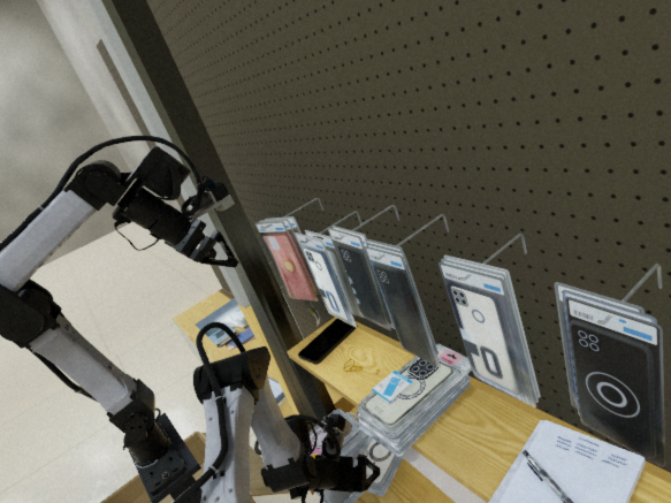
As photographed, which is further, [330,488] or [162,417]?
[162,417]

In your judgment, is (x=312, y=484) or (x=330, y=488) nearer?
(x=312, y=484)

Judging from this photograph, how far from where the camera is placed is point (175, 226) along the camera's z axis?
792 millimetres

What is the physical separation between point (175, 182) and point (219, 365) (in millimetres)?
301

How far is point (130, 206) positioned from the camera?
747mm

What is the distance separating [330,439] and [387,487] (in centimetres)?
16.8

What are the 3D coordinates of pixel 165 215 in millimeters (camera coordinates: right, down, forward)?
(-287, -60, 779)

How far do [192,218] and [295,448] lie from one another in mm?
443

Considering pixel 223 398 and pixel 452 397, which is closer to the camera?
pixel 223 398

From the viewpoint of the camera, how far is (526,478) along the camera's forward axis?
0.626 metres

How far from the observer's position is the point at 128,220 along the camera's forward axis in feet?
2.540

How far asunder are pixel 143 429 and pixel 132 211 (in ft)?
1.327

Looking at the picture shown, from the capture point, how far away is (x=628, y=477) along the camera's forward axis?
581 mm

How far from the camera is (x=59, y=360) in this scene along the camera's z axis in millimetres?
780

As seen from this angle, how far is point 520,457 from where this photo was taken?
25.92 inches

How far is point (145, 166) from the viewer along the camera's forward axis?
29.54 inches

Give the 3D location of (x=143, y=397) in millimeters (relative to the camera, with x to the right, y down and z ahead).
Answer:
(-353, 268, 855)
